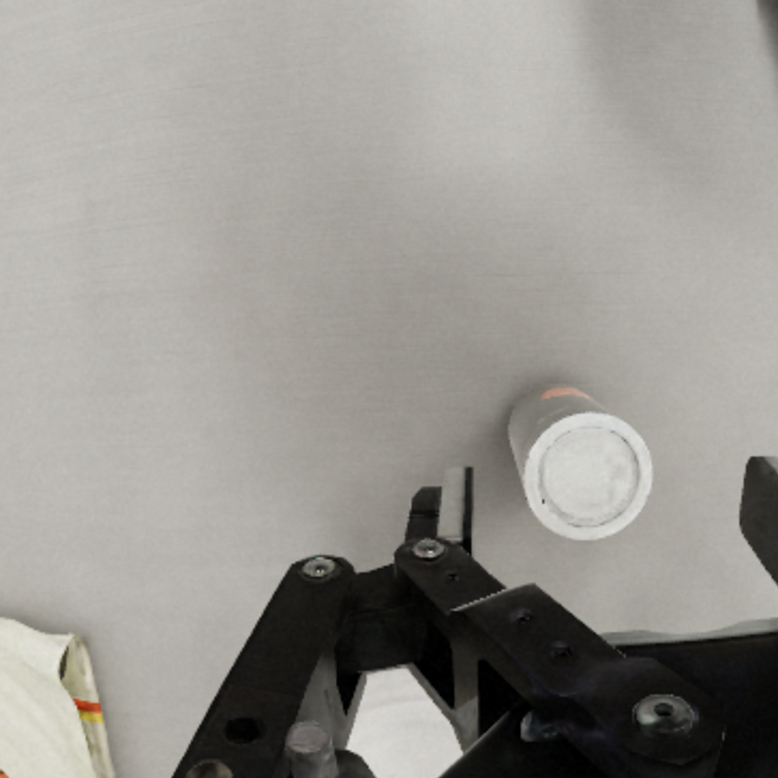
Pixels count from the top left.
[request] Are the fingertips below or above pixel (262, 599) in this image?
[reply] Above
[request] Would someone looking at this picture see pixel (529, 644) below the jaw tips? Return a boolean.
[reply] True
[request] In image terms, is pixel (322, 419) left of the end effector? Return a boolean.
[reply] True
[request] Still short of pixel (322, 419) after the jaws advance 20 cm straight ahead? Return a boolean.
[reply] False
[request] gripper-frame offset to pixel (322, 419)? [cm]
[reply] 10.0 cm to the left, 2.8 cm down and 12.4 cm forward
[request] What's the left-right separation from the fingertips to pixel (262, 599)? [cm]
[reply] 13.4 cm to the left
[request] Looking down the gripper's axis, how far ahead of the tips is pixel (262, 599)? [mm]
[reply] ~107 mm
